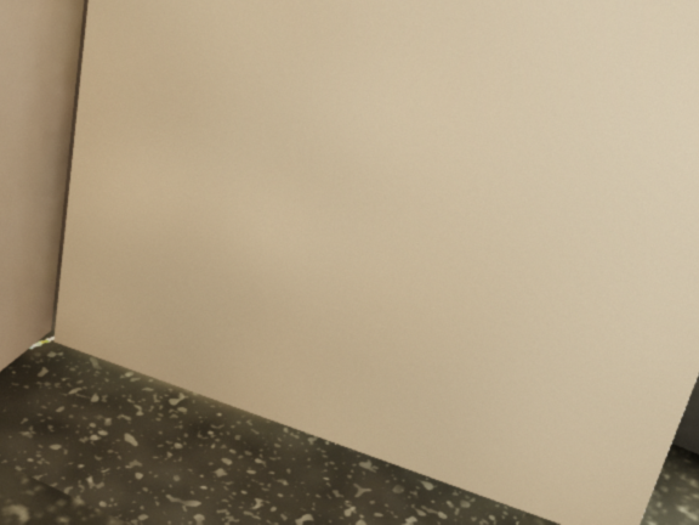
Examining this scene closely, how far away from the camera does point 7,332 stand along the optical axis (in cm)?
136.7

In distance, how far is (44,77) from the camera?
125.3 centimetres

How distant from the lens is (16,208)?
129.4 centimetres

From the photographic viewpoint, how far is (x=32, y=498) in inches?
49.09

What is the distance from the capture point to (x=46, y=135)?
129.5 cm

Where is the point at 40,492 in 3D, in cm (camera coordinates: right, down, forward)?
(-26.4, 19.7, 125.5)

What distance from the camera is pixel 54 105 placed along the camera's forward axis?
128.7cm

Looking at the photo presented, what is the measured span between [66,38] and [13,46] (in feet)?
0.264

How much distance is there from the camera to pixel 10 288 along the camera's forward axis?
133.9 centimetres

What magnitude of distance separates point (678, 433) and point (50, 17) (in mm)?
708

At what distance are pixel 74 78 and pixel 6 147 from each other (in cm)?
10.3

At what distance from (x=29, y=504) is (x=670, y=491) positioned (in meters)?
0.608

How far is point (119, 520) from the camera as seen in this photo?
124.5cm

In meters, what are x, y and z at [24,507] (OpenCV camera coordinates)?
(-0.274, 0.206, 1.237)

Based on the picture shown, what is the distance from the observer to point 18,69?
1.210m

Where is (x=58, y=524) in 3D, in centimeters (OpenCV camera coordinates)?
(-24.3, 21.9, 122.7)

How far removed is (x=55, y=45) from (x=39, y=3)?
0.057 metres
